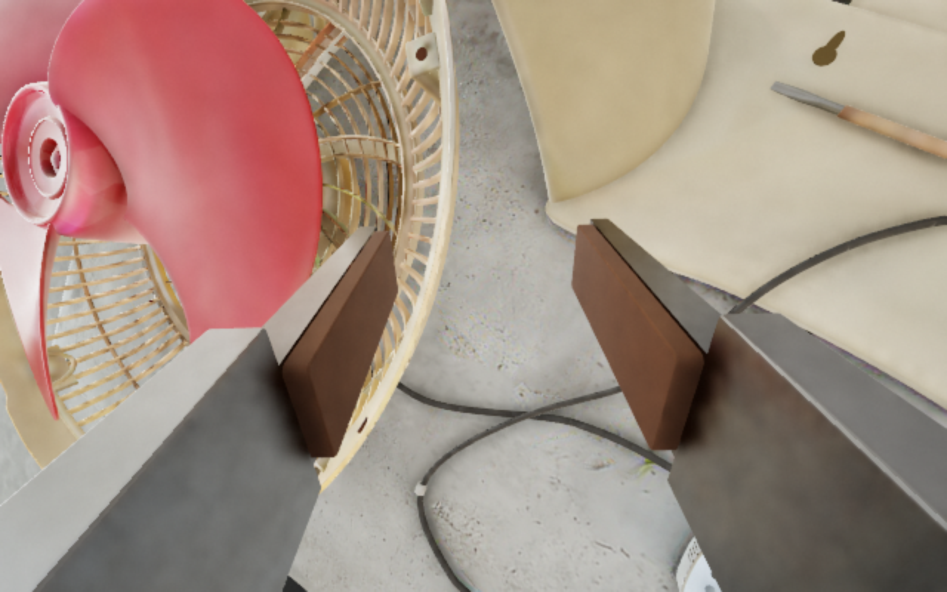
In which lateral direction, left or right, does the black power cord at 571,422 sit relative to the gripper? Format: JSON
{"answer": "right"}
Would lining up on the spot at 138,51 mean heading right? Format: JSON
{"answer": false}
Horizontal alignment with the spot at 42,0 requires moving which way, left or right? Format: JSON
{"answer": "left"}
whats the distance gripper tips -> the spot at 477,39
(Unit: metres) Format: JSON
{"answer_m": 0.272}
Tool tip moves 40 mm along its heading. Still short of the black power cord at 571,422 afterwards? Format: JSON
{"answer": true}
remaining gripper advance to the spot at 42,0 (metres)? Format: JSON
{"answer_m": 0.162}
